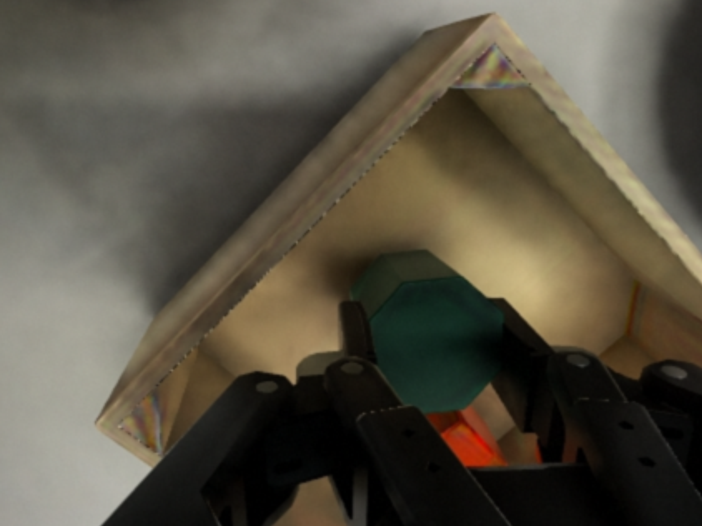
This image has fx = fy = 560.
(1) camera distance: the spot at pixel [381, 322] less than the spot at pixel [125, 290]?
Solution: Yes
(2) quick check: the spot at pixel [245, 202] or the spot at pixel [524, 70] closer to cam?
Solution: The spot at pixel [524, 70]
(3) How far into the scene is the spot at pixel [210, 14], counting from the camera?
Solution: 16.3 cm
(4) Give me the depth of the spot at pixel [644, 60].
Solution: 18.0 cm
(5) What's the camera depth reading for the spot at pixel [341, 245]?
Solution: 18.6 cm
